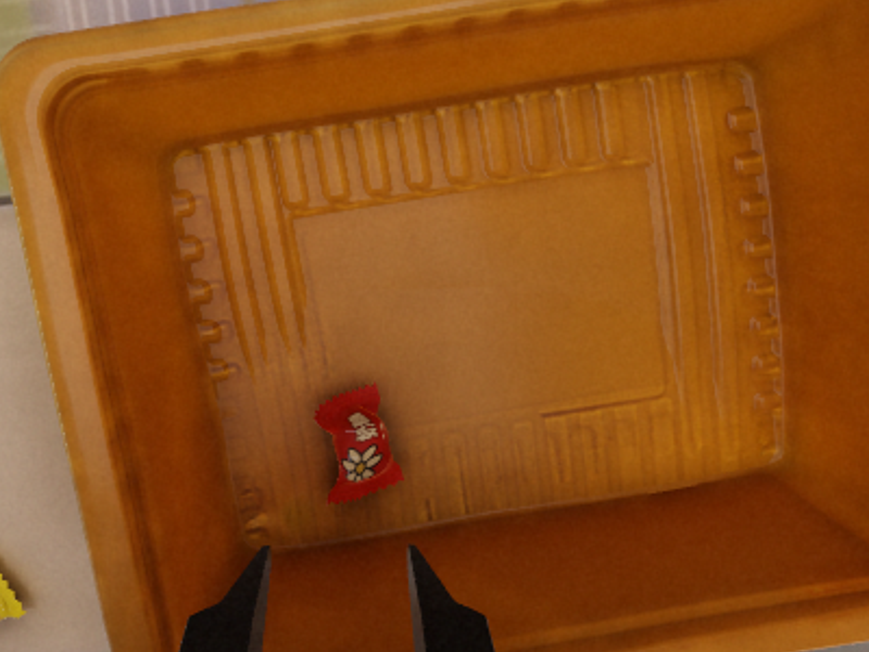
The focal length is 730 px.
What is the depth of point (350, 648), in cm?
22.2
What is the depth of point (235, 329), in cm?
25.7
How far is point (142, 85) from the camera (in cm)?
19.3
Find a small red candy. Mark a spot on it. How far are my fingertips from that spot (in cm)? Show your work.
Where the fingertips would meet: pixel (339, 558), depth ≈ 17.7 cm
Small red candy: pixel (357, 470), depth ≈ 24.3 cm
Ahead = object depth − fingertip depth = 24.3 − 17.7 = 6.6 cm
Right of the fingertips ≈ 0.5 cm
Down from the fingertips ≈ -0.2 cm
Total distance = √(ahead² + right² + down²) = √(6.6² + 0.5² + (-0.2)²) = 6.6 cm
